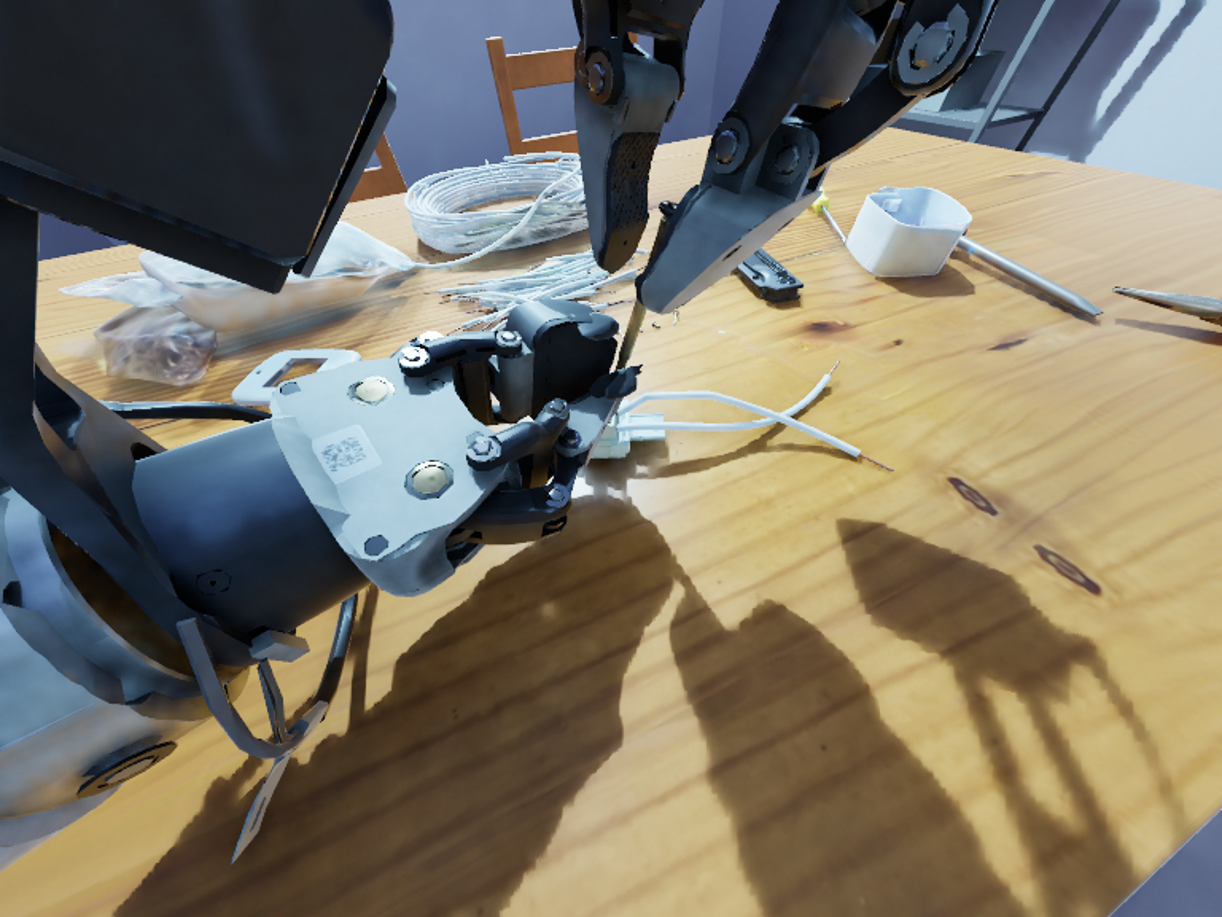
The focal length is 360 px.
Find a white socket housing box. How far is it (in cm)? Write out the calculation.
Position in the image: (880, 233)
Opposite edges: (862, 205), (946, 258)
Size in pixels = √((946 − 862)² + (258 − 205)²) = 99 px
Physical size ≈ 8.9 cm
Distance from the camera = focal length × physical size ÷ size in pixels = 360 × 8.9 ÷ 99 = 32.4 cm
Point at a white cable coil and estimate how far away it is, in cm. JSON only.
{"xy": [554, 223], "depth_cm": 39.5}
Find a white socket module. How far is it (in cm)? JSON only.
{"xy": [608, 443], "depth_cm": 20.1}
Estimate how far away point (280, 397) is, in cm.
10.5
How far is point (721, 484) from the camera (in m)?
0.20
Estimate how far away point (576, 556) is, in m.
0.18
